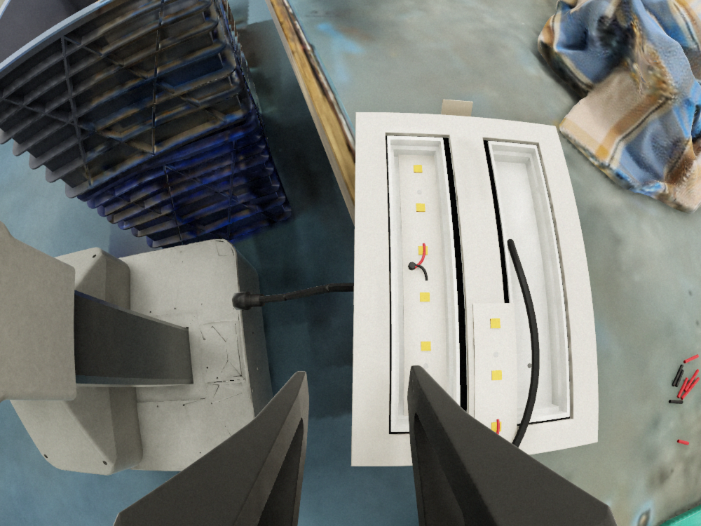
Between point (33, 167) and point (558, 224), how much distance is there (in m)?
0.736

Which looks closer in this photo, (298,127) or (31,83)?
(31,83)

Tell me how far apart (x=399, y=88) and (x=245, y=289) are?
669 millimetres

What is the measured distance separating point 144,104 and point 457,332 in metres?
0.578

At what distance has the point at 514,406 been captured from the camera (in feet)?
0.414

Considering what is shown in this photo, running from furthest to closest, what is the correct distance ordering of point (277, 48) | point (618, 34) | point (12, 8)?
point (277, 48)
point (12, 8)
point (618, 34)

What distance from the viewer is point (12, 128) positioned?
392mm

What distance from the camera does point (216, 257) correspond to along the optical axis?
0.779 metres

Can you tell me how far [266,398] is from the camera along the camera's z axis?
0.808 meters

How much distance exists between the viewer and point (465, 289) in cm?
14.2

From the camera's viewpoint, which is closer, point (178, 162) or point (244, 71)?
point (178, 162)

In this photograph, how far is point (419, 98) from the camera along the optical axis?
0.708 ft

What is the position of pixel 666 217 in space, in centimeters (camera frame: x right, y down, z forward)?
(21.6, -3.1, 19.0)

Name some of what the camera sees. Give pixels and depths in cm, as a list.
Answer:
- white led strip (491, 374): 13.0 cm

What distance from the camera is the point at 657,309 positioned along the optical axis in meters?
0.173

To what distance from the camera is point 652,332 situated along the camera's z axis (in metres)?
0.169

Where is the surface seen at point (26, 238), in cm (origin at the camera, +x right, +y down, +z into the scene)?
(-127.1, -9.4, 107.8)

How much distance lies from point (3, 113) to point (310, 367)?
0.876 meters
